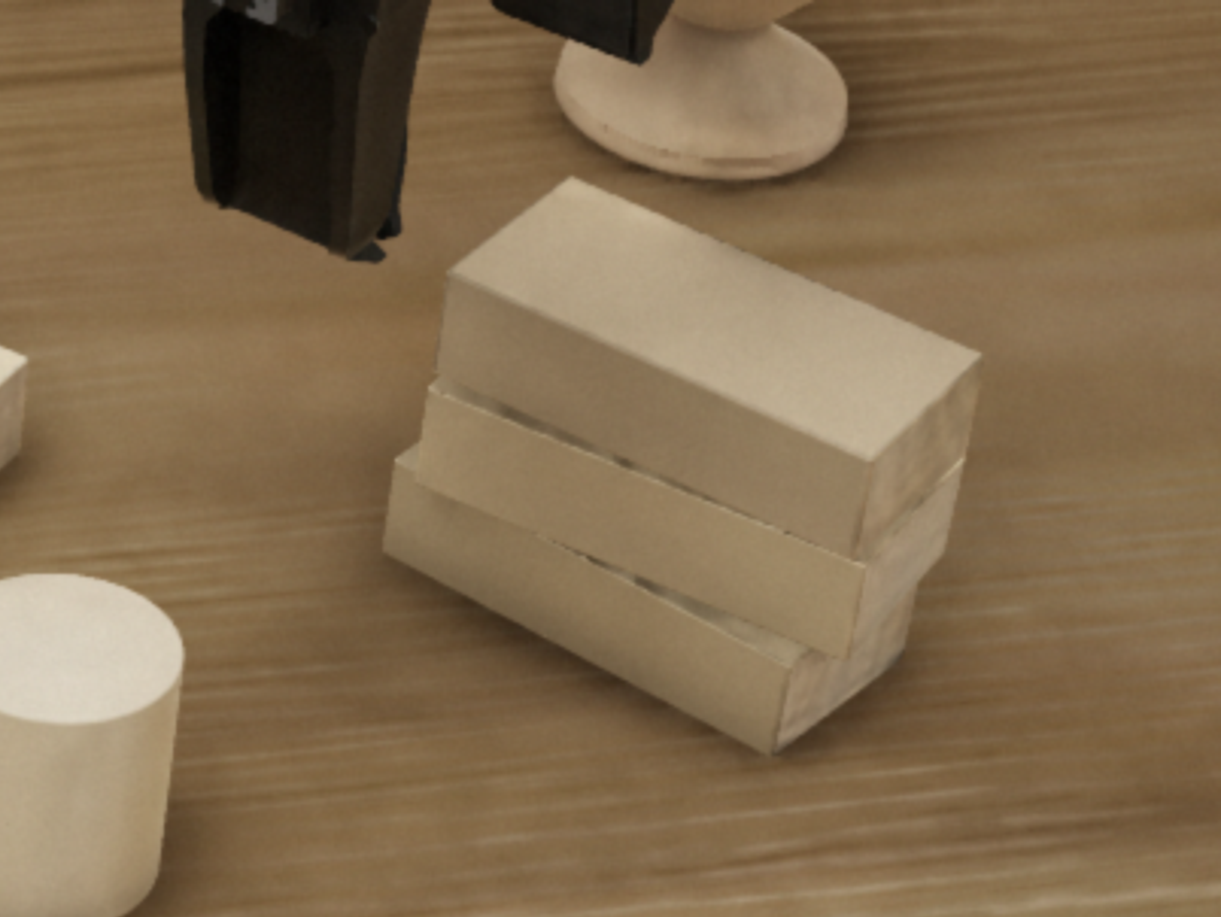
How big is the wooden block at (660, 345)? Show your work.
True size ≈ 6.4 cm
Endpoints: (462, 260), (947, 470)
Apparent size = √((947 - 462)² + (470 - 260)²) = 529 px
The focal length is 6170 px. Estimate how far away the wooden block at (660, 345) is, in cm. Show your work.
Depth = focal length · true size / apparent size = 6170 · 6.4 / 529 = 74.6 cm
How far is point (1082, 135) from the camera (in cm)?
87.9
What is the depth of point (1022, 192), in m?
0.865
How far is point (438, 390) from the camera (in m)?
0.757
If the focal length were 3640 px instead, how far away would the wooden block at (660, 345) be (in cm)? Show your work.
Depth = focal length · true size / apparent size = 3640 · 6.4 / 529 = 44.0 cm
